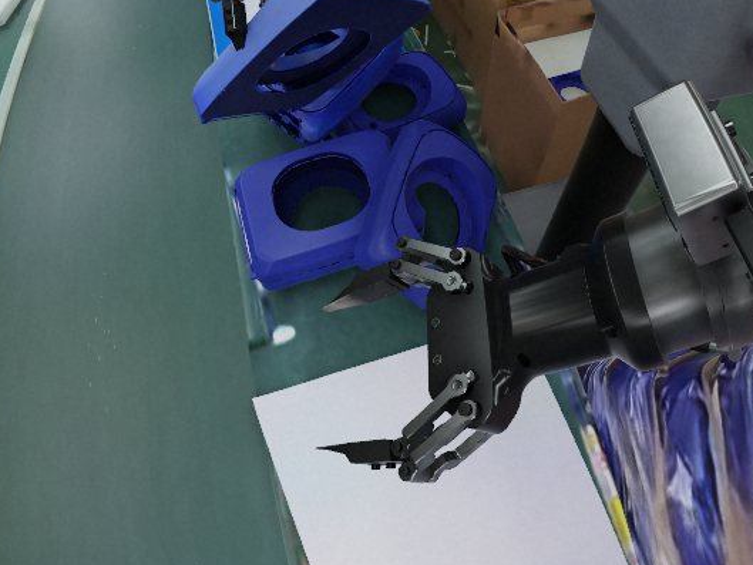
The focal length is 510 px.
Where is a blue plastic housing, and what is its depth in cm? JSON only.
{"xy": [312, 258], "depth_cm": 61.7}
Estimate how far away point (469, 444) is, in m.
0.23
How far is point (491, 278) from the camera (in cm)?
23.6
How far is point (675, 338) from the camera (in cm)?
16.2
